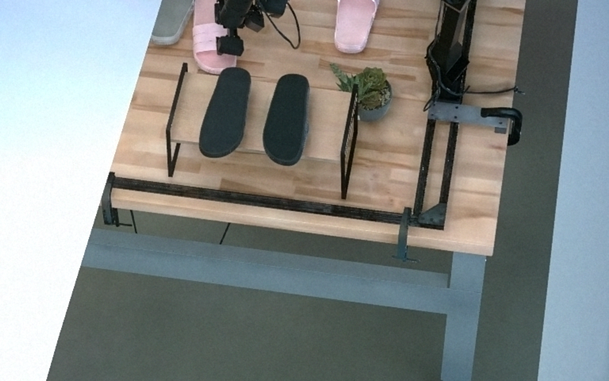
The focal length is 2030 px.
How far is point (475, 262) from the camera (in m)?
4.705
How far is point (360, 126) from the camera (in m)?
4.752
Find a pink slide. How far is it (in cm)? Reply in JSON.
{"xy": [352, 31], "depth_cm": 489.4}
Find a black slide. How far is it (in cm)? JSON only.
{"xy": [285, 151], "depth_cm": 445.4}
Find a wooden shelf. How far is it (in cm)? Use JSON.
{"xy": [324, 137], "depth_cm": 454.9}
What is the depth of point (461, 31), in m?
4.922
